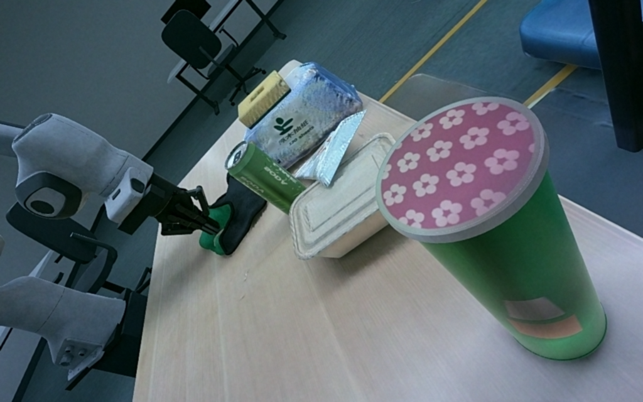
Query: So how far away from us is the yellow sponge at 252,115 in this picture? I need it in m.
Result: 0.596
Query: depth from camera for the snack bag at 323,157
I need it in m.
Result: 0.469
Query: What's the distance from my viewpoint to the green drink can at 257,171? I need it in m.
Result: 0.476
Query: Camera-wise, the point at 370,157 or the point at 280,283, which is closer?
Result: point at 370,157
